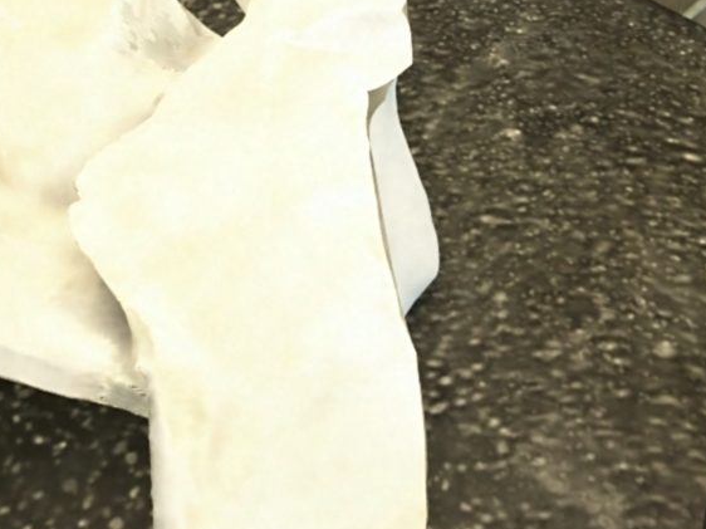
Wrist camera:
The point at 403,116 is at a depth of 287mm.
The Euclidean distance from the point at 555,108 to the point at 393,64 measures 110mm.
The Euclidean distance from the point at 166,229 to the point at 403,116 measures 148mm.
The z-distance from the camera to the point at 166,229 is 152mm.
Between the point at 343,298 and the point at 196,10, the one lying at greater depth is the point at 196,10.
